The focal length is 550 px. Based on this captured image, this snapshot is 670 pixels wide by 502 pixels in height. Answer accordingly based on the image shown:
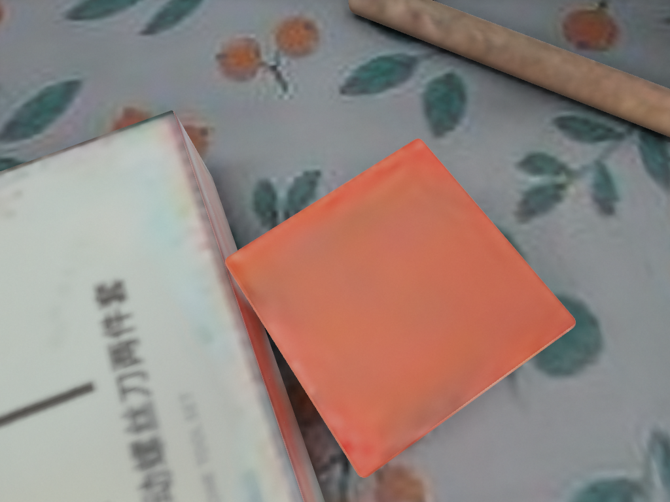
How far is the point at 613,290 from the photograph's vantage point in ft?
0.698

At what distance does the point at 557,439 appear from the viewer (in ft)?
0.642

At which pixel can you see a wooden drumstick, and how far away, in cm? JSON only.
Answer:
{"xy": [564, 81], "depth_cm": 23.2}

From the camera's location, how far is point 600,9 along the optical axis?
10.18 inches

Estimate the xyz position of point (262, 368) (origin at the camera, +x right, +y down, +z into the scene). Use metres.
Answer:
(-0.022, 0.035, 0.162)

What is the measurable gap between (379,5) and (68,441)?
21.3cm

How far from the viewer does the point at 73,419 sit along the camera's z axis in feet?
0.515

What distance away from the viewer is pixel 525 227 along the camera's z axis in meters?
0.224

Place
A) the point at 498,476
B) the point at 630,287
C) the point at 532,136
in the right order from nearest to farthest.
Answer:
the point at 498,476, the point at 630,287, the point at 532,136

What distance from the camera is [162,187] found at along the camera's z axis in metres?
0.181

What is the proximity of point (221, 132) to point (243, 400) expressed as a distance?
135 millimetres

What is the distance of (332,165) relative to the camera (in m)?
0.239

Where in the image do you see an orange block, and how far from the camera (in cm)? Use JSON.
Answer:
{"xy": [424, 279], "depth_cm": 14.7}

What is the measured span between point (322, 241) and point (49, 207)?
96mm

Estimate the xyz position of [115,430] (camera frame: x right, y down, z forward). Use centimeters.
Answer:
(-6.2, 5.1, 15.5)

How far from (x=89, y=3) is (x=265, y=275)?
21.2 centimetres

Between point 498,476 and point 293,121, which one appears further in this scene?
point 293,121

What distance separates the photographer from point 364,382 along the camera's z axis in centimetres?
13.9

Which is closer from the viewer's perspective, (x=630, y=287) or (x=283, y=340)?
(x=283, y=340)
